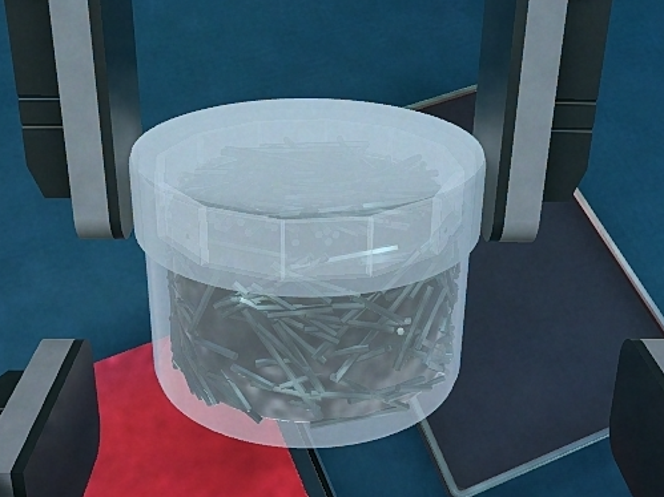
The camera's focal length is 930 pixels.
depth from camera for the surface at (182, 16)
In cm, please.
33.5 cm
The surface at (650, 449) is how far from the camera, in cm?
13.8 cm
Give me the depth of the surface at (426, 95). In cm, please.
31.9 cm
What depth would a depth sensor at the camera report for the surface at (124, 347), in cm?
27.0 cm
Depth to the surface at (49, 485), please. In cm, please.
12.5 cm
